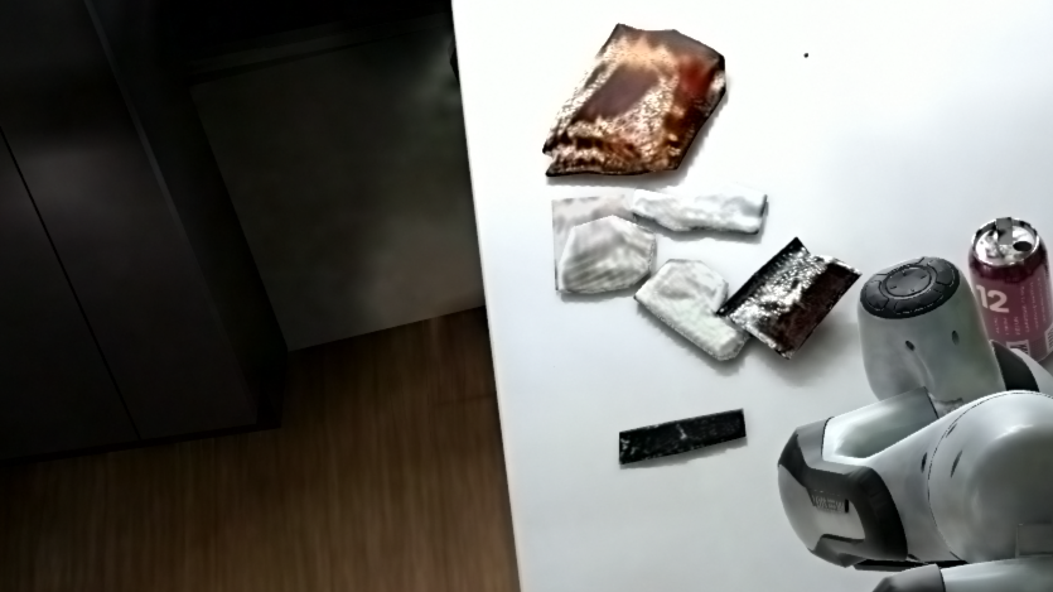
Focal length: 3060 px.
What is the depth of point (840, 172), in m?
2.776
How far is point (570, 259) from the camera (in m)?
2.754
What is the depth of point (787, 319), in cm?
262.4
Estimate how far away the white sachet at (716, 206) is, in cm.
289.8
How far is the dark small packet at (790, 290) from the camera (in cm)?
276.0
